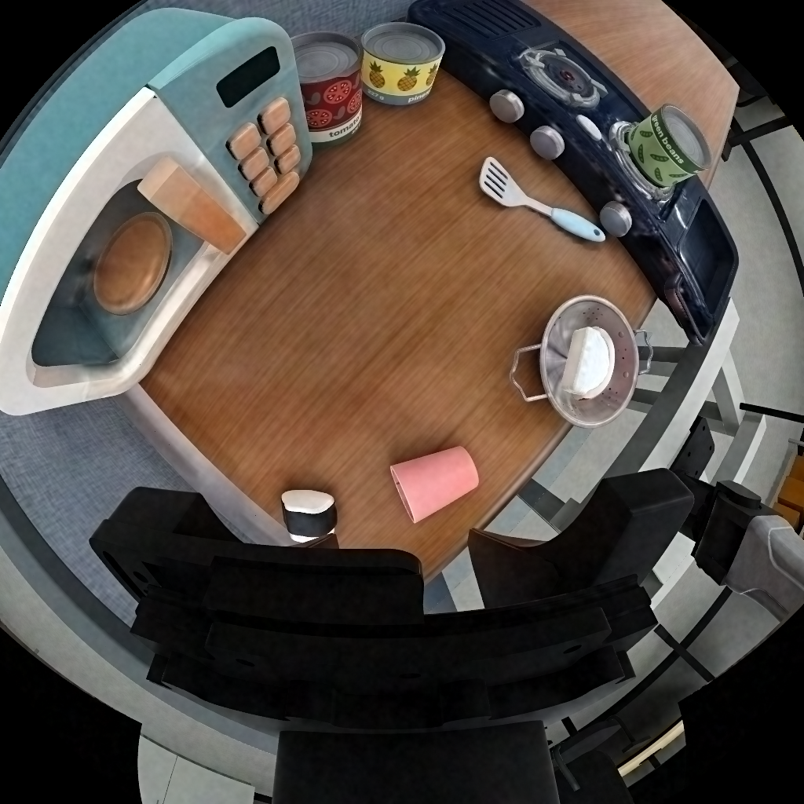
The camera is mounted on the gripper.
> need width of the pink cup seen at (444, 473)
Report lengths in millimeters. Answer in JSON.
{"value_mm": 37}
